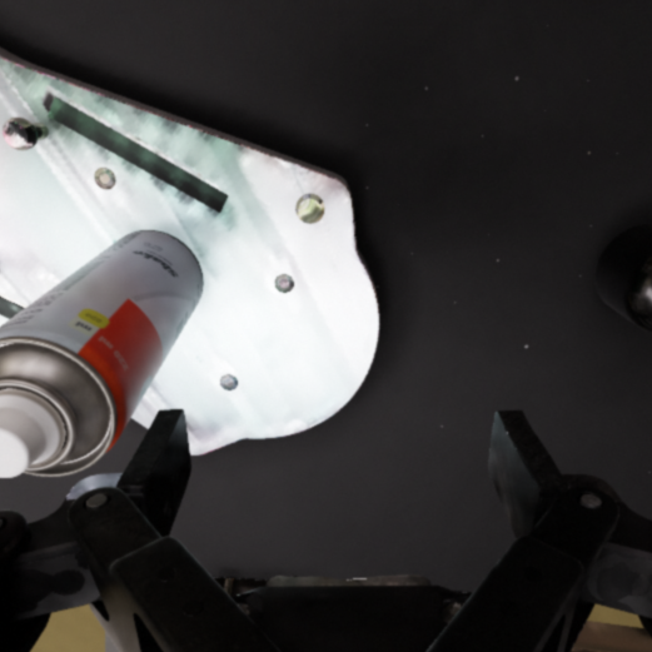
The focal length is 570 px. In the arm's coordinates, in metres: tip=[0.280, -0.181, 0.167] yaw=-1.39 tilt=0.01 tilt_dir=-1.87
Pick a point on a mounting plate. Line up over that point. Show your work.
Mounting plate: at (253, 203)
Going straight down, the gripper lands at: (333, 273)
Offset right in the image: about -0.041 m
Offset up in the image: about 0.038 m
Image right, in the arm's axes = (cos(yaw), sin(yaw)) = (cos(-1.39), sin(-1.39)) = (0.180, -0.984)
Image up, in the arm's axes = (-sin(yaw), cos(yaw)) = (0.984, 0.180)
Move = offset right * image right + offset up * image up = -0.041 * (0.180, -0.984) + 0.038 * (0.984, 0.180) = (0.030, 0.047) m
Target = tip + move = (0.280, -0.181) + (0.030, 0.047) = (0.310, -0.134) m
Length of the move = sqrt(0.030^2 + 0.047^2) = 0.056 m
Already lined up (within 0.02 m)? 0.056 >= 0.02, so no
